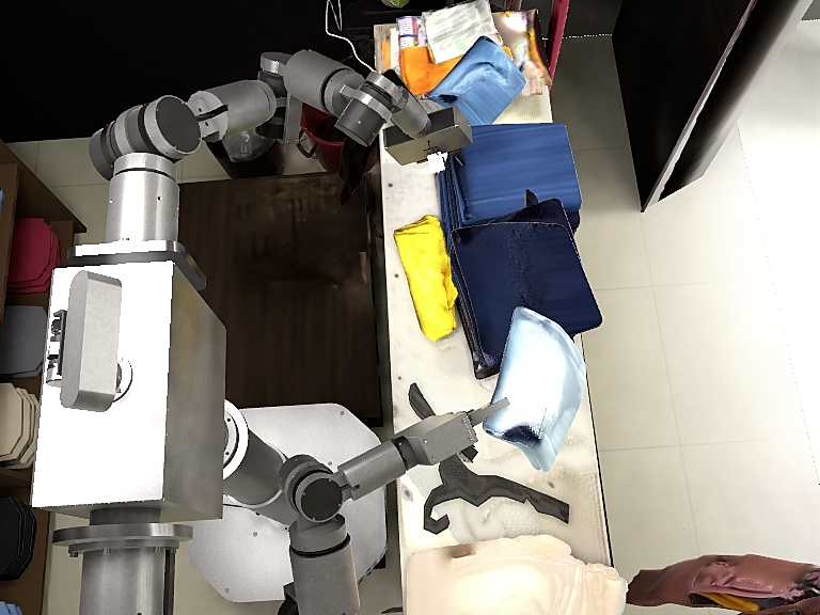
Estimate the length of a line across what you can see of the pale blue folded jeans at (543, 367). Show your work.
Real size: about 20.2 cm
Endpoints: (521, 450), (556, 323)
Apparent size = sqrt((556 - 521)^2 + (450 - 323)^2) = 132 px
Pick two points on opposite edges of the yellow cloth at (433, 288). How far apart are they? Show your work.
Real size: about 26.5 cm
Endpoints: (414, 222), (447, 335)
Apparent size = sqrt((447 - 414)^2 + (335 - 222)^2) = 118 px
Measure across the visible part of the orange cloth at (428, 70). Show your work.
Real size: about 11.8 cm
Endpoints: (400, 70), (450, 70)
Apparent size = 450 - 400 = 50 px
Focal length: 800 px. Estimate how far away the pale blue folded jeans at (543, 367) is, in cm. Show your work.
Depth = focal length * real size / apparent size = 800 * 20.2 / 132 = 122.4 cm
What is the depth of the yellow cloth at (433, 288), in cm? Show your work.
Depth = focal length * real size / apparent size = 800 * 26.5 / 118 = 179.7 cm
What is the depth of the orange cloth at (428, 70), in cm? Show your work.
Depth = focal length * real size / apparent size = 800 * 11.8 / 50 = 188.8 cm
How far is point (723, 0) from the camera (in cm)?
219.8
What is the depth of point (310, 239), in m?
2.92
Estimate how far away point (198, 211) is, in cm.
296.6
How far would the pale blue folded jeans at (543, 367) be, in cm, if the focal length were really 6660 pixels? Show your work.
Depth = focal length * real size / apparent size = 6660 * 20.2 / 132 = 1019.2 cm
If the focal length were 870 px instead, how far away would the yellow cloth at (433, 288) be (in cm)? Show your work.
Depth = focal length * real size / apparent size = 870 * 26.5 / 118 = 195.4 cm
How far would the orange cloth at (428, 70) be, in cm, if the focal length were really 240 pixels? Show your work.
Depth = focal length * real size / apparent size = 240 * 11.8 / 50 = 56.6 cm
